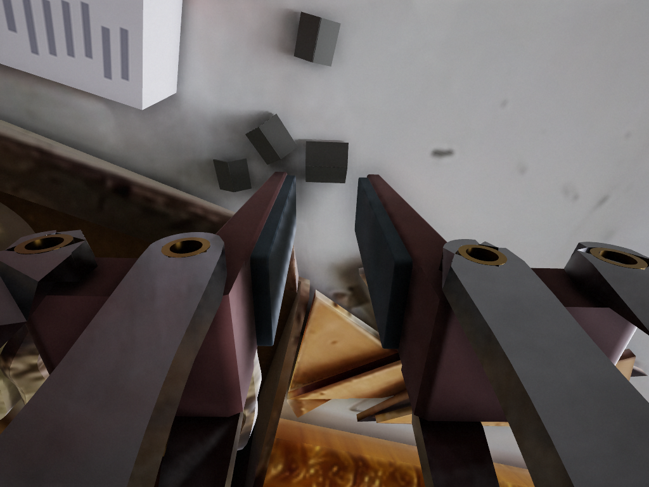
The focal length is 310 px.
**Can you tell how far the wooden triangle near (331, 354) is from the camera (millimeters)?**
156 millimeters

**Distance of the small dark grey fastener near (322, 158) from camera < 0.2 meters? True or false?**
true

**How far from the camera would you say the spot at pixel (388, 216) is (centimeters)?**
7.1 centimeters

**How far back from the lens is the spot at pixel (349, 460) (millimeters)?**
185 millimeters

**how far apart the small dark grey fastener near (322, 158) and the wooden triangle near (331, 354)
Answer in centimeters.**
9.9 centimeters

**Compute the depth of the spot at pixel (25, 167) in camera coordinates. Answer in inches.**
4.0 inches

